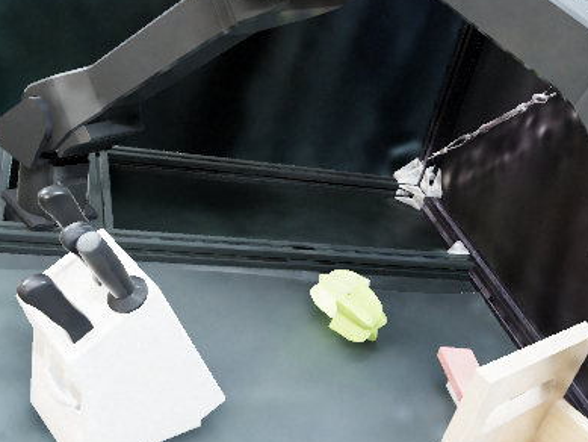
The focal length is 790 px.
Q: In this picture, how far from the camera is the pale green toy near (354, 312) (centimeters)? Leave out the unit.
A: 65.4
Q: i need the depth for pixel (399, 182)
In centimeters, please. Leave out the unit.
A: 94.3
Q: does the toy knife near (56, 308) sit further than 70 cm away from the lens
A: No
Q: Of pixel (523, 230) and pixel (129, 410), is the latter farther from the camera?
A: No
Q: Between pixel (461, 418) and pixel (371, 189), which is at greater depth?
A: pixel (371, 189)
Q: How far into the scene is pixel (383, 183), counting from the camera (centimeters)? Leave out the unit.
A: 93.5
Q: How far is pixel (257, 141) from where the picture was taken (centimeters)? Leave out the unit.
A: 90.0
